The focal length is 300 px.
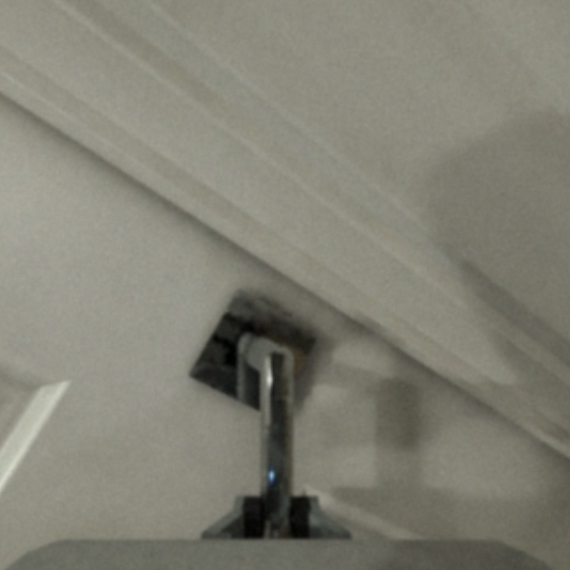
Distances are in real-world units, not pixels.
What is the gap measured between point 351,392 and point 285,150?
17.7 cm

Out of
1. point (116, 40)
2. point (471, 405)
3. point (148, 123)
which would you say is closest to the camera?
point (116, 40)

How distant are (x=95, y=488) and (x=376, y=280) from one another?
0.694ft

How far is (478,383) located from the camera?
0.209m

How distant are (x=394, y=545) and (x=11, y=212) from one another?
0.838 feet

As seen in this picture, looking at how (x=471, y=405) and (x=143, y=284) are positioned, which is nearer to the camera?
(x=143, y=284)

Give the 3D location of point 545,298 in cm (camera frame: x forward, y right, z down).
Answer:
(13.3, 11.4, 0.9)

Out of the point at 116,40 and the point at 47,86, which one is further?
the point at 47,86

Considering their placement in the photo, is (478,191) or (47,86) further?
(47,86)

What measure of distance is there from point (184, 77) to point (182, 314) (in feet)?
0.417

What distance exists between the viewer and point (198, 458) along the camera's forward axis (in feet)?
0.606

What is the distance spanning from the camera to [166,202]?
20.0cm

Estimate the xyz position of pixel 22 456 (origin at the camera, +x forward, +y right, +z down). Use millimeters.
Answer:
(158, -155, 103)

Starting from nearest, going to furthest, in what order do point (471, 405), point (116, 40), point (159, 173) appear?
point (116, 40), point (159, 173), point (471, 405)

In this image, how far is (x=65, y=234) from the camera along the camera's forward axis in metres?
0.181

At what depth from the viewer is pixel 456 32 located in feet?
0.423

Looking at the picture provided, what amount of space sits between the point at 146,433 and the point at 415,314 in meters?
0.184

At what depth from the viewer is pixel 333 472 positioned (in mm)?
211

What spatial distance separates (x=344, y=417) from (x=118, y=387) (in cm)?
16.2

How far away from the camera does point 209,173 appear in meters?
0.154

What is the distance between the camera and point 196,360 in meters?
0.185

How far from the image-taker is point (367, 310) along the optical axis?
18.9 centimetres

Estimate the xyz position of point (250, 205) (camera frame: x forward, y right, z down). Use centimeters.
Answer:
(16.2, -1.9, -3.8)
